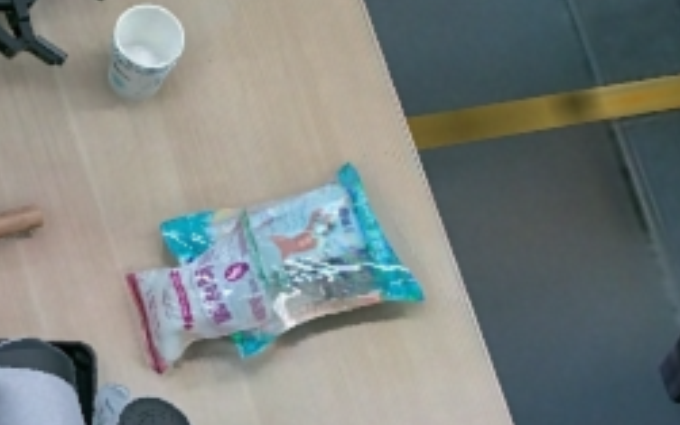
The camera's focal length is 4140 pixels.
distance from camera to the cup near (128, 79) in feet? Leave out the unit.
14.3

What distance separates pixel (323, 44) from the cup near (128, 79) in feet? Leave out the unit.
0.8

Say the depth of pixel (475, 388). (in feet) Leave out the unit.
14.2

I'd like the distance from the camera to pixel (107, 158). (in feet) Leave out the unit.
14.3

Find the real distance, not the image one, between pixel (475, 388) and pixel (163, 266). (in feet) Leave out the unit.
1.1

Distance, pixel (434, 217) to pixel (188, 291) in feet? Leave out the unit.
1.0

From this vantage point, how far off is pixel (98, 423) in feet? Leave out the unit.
13.5

